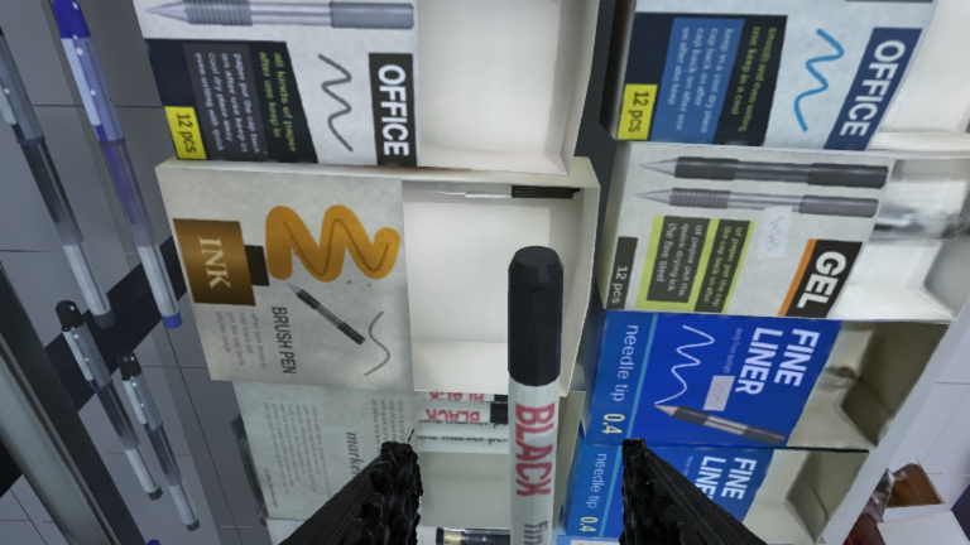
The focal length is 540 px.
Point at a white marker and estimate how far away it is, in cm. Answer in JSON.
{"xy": [526, 515], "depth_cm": 12.2}
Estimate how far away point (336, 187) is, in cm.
19.1
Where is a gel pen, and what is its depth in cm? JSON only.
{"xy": [87, 270], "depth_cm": 24.1}
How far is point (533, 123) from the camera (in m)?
0.211
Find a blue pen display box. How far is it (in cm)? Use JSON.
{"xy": [759, 394], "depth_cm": 24.4}
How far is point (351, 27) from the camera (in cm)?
17.1
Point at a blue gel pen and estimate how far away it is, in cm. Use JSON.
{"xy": [148, 247], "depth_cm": 23.4}
